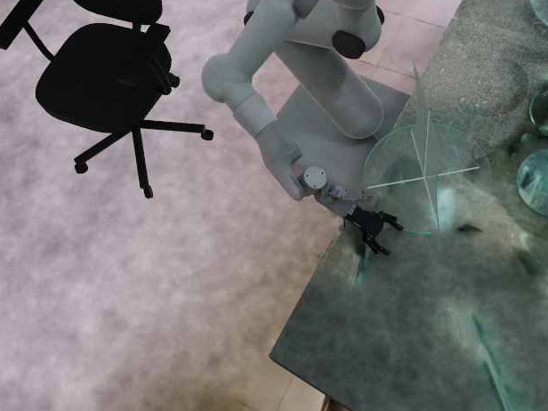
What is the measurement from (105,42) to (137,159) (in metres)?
0.501

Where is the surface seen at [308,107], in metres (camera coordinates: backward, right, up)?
(-2.498, 0.136, 0.388)

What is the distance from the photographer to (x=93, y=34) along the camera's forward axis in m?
2.602

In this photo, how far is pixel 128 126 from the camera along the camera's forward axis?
2412 mm

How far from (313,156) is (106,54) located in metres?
0.929

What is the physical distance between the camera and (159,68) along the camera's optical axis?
2.314m

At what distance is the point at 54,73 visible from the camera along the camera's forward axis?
254.2cm

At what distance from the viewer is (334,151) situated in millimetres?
2385

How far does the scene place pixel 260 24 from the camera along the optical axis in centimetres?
151.3

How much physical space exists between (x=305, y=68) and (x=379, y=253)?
0.819 m

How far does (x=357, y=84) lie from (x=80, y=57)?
1.134 meters

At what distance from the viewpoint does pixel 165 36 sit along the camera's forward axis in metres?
2.250

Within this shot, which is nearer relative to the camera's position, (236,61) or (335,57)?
(236,61)

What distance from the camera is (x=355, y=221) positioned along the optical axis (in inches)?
62.17

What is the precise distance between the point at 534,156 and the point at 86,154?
6.261ft

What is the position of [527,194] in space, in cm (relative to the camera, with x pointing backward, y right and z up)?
(-160.2, 64.6, 2.8)

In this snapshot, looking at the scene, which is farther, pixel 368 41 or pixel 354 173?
pixel 354 173

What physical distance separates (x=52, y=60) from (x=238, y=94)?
4.357ft

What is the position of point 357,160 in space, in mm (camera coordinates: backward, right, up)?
(-2350, 310, 167)

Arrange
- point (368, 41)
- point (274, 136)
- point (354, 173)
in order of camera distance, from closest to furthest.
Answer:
point (274, 136) → point (368, 41) → point (354, 173)

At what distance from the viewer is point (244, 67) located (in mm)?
1561

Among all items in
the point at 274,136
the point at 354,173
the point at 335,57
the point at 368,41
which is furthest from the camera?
the point at 354,173
